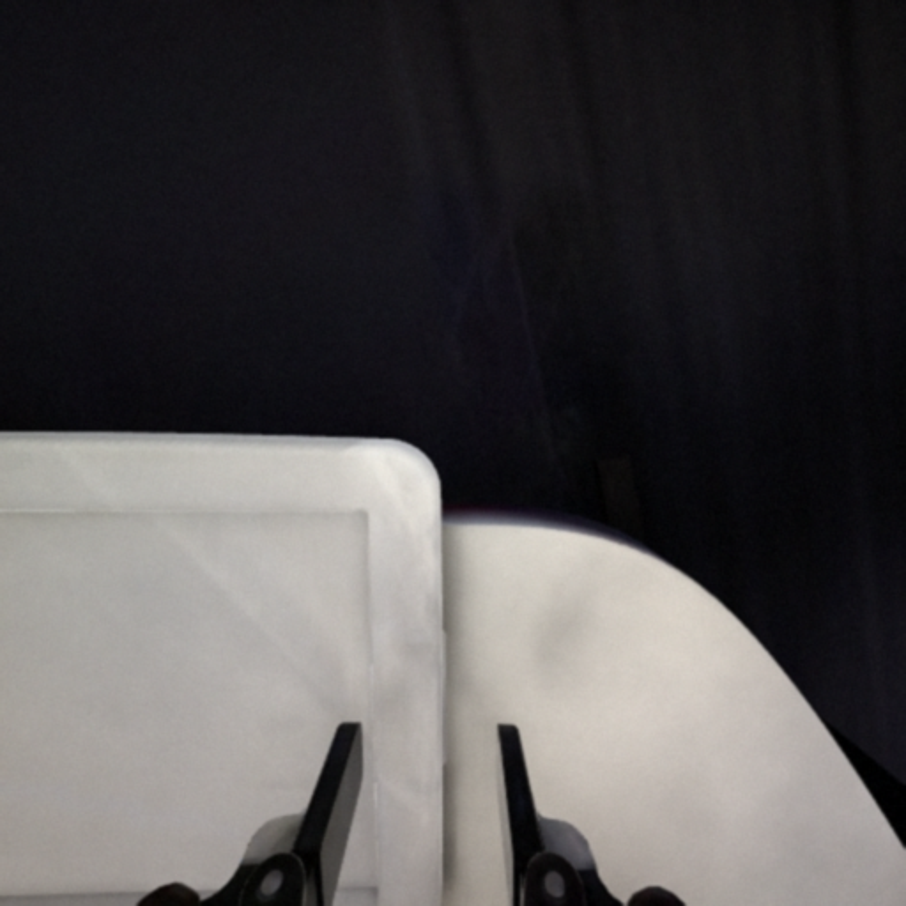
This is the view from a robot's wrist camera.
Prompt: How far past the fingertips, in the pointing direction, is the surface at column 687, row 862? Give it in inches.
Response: around 1.0 inches

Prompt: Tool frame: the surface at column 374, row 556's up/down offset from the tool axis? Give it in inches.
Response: up: 2.3 inches

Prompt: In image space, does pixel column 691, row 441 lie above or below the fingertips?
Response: above

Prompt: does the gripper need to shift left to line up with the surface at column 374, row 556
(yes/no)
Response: yes

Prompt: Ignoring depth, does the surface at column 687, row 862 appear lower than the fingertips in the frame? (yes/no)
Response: yes

